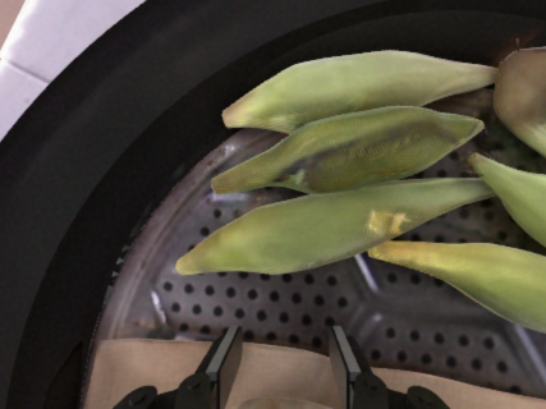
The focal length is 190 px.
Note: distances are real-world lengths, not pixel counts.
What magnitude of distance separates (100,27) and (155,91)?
4.19 inches

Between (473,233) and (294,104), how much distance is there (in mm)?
157

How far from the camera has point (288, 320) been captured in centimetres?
14.3

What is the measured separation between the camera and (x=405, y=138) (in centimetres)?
9.9

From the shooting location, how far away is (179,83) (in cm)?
12.4

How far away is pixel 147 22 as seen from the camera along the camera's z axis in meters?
0.110

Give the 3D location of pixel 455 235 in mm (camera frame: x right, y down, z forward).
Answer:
(136, 23, 128)

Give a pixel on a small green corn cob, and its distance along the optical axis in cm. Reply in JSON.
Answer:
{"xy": [349, 155], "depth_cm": 10.1}

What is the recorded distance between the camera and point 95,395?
142 millimetres

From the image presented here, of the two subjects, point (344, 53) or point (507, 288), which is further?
point (344, 53)

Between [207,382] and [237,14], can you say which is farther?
[237,14]

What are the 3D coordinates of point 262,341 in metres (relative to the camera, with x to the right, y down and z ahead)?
(-0.005, 0.102, 0.145)

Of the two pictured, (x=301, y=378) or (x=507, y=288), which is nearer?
(x=507, y=288)

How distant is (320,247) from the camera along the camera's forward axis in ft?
0.339

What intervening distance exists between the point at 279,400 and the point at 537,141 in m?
0.221

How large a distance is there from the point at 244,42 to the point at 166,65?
0.047 m

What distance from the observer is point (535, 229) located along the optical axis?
10.2cm

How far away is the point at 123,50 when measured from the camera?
0.373ft
